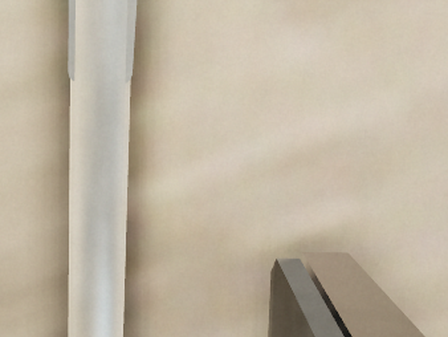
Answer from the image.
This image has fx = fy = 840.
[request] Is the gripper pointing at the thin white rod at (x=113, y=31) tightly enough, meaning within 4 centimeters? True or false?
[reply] True.
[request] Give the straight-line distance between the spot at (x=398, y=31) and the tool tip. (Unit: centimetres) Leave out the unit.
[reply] 4.0
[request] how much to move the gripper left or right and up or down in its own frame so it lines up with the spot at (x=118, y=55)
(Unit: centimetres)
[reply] right: 0.2, up: 2.4
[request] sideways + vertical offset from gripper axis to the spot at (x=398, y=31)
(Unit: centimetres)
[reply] right: 2.8, up: 2.5
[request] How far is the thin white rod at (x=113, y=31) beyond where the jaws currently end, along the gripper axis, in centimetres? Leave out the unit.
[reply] 0.5
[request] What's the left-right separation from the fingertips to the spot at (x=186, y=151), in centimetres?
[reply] right: 0.9
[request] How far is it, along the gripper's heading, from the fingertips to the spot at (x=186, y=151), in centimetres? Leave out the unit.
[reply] 1.2
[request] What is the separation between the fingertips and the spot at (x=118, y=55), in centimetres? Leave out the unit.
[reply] 2.5
